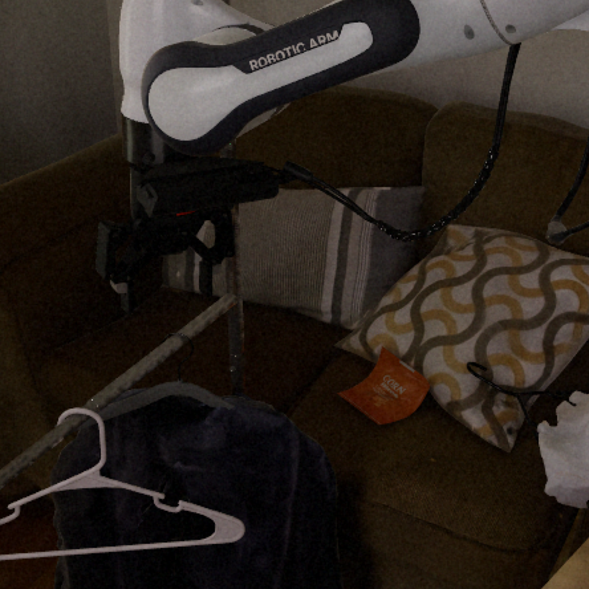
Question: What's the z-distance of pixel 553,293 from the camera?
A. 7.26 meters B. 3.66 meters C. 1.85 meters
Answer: C

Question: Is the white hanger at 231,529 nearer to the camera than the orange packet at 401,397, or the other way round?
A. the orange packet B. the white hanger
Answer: B

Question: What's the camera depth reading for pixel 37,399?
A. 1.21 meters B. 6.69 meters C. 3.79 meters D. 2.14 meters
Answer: D

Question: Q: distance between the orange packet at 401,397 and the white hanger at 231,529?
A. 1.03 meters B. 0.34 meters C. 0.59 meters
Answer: C

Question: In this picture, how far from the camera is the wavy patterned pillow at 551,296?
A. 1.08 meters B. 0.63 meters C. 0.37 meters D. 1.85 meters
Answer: D

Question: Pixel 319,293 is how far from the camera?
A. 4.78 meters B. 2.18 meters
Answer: B

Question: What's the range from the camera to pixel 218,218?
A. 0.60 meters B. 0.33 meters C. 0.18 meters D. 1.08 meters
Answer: D

